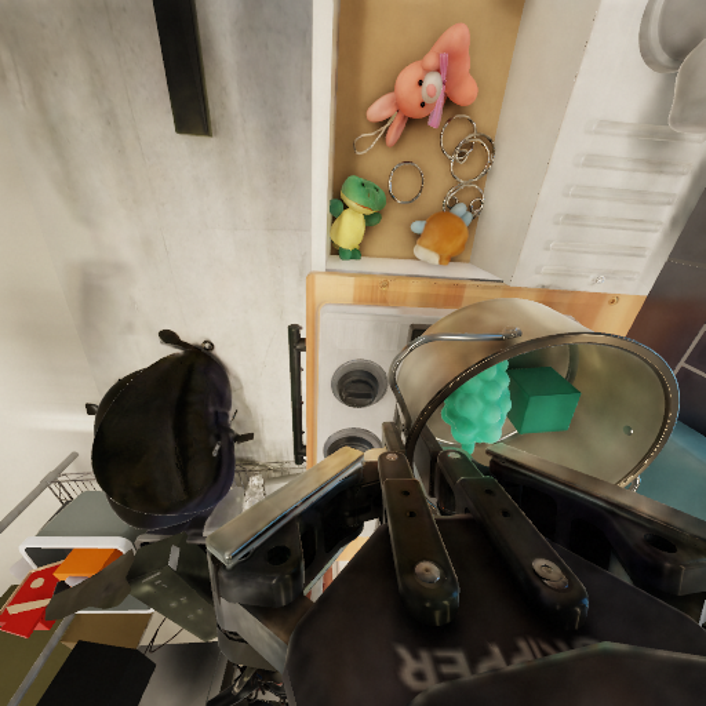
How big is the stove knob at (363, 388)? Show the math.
Physical size ≈ 3.6 cm
Opposite edges: (336, 388), (379, 388)
Size in the image = 379 - 336 = 43 px
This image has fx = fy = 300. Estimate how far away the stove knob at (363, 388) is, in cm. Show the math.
Depth = focal length · physical size / size in the image = 300 · 3.6 / 43 = 25.1 cm
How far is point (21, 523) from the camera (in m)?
1.230
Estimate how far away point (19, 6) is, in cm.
55.6
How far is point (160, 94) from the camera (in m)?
0.619
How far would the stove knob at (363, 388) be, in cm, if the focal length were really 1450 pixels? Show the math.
Depth = focal length · physical size / size in the image = 1450 · 3.6 / 43 = 121.4 cm
